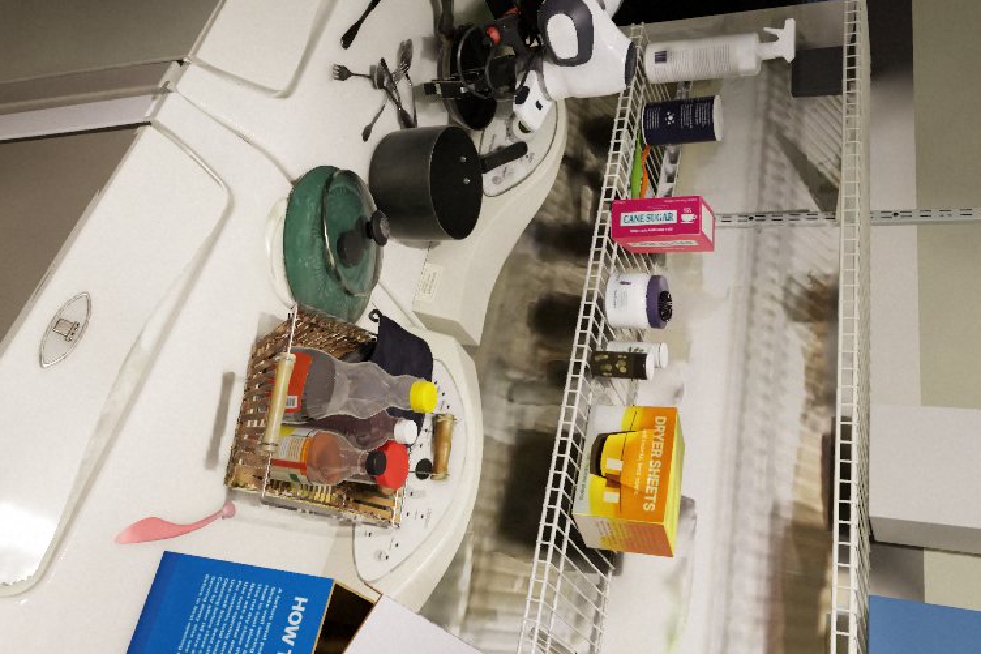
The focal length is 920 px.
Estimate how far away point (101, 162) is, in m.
1.140
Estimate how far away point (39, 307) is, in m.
1.003
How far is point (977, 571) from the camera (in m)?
1.317
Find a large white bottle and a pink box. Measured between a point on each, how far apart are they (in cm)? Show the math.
Large white bottle: pixel (665, 55), depth ≈ 172.3 cm
Pink box: pixel (694, 226), depth ≈ 146.8 cm
Difference in the image plane ≈ 31.6 cm
Depth difference = 172.3 − 146.8 = 25.5 cm
Distance = √(difference in the image plane² + depth difference²) = √(31.6² + 25.5²) = 40.6 cm
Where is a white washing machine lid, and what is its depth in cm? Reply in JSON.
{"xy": [5, 346], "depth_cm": 97.4}
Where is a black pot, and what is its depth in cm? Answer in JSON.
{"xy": [427, 174], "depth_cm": 138.6}
